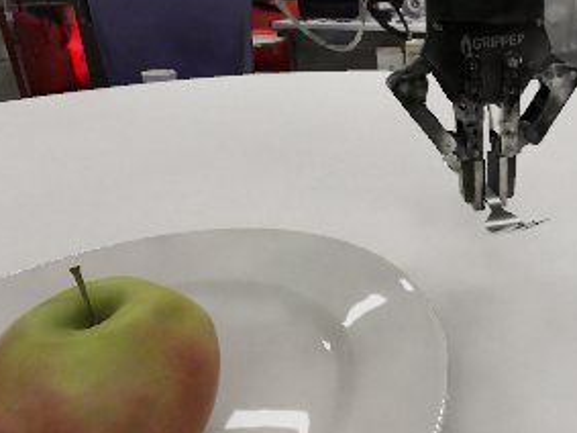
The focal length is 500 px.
- How far would I have to move to get from the apple at pixel (78, 380) to pixel (439, 111) in a straight line? (in cm) Spell it out.
- Sixty centimetres
- Is the apple at pixel (78, 380) less than 29 centimetres away from where the picture was taken?
- Yes
- Estimate the camera's range to pixel (502, 319). (in cm) Spell it out.
- Twenty-six centimetres
- Give me the range from the camera to pixel (439, 111). (in cm) Spell it out.
- Sixty-eight centimetres
- Which sits further from the lens, pixel (221, 333) or pixel (147, 19)?
- Pixel (147, 19)
- What's the range from the camera to pixel (84, 413)? (in cm) Spell it out.
- Eighteen centimetres
- distance camera pixel (43, 103)
(in cm) Spell it out.
- Ninety centimetres
